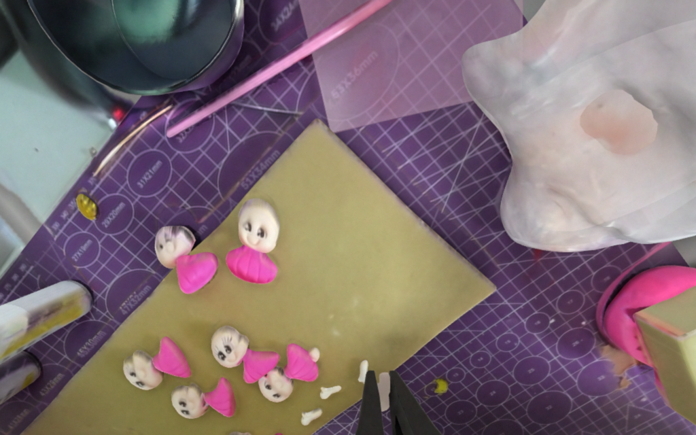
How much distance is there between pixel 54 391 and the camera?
6.82 inches

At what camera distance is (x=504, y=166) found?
131 mm

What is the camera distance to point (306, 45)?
0.11 m

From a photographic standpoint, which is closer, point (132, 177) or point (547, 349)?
point (132, 177)

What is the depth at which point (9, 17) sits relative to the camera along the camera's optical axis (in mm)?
118

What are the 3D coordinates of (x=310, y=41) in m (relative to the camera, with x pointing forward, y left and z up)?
(0.110, 0.018, 0.083)

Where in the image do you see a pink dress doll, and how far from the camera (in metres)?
[197, 272], 0.131 metres

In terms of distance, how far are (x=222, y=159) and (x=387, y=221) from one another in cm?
9.9

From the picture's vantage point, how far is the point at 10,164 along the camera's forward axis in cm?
13.6

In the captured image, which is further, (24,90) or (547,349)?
(547,349)

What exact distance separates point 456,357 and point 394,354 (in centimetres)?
4.7

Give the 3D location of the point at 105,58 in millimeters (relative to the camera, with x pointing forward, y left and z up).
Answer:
(103, 107, 70)

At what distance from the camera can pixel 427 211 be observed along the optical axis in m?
0.14

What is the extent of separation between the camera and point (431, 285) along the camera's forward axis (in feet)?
0.45

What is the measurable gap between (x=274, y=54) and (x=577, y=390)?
29.5cm

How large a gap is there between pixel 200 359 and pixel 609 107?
0.24 m

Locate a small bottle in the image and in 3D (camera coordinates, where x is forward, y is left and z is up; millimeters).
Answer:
[35, 312], at (124, 167, -51)

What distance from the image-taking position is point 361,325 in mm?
145
